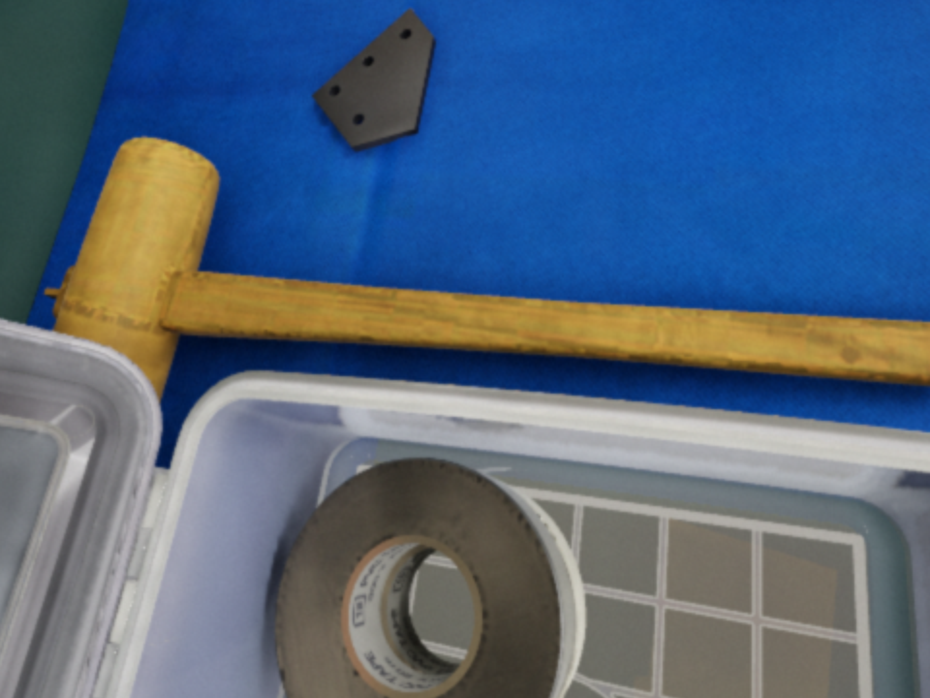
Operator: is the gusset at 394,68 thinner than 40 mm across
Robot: No
